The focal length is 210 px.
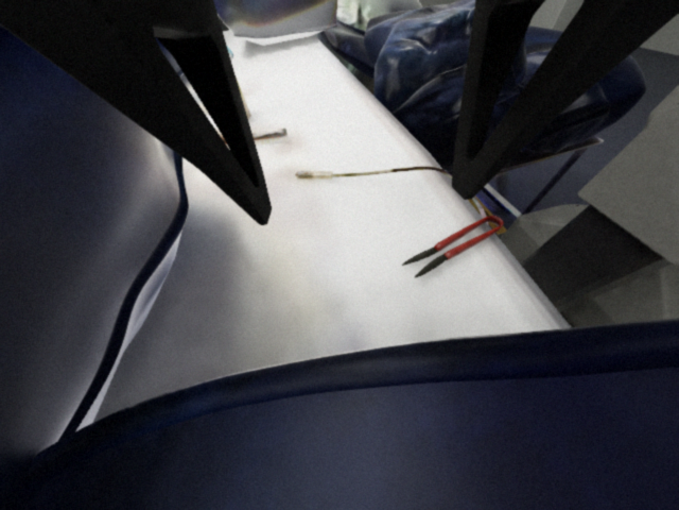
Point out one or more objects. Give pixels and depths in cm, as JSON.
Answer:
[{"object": "thin beige cord", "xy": [312, 174], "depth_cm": 26.3}, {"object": "brown stick", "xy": [266, 135], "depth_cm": 32.1}, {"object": "red handled thread snips", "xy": [427, 268], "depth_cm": 17.6}]

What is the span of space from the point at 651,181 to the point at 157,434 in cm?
56.7

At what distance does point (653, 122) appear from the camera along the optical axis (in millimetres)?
278

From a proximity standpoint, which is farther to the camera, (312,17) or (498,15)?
(312,17)

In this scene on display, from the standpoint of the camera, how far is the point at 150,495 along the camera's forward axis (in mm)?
61

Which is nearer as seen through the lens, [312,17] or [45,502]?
[45,502]

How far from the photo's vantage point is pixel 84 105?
0.231ft

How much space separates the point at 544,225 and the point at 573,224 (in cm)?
26.5

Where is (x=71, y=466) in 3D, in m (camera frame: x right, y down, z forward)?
(-0.092, 0.073, 0.072)

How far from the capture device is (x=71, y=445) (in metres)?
0.074

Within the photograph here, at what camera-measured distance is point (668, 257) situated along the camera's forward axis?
0.293 meters

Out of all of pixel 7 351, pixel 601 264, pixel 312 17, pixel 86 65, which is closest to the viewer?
pixel 86 65

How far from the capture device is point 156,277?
0.163 m

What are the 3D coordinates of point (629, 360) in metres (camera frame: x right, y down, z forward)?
(0.071, 0.026, 0.051)

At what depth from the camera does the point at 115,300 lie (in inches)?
4.49

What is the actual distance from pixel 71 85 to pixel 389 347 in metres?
0.128

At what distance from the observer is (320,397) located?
2.40 inches

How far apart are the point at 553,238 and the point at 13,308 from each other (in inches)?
27.05
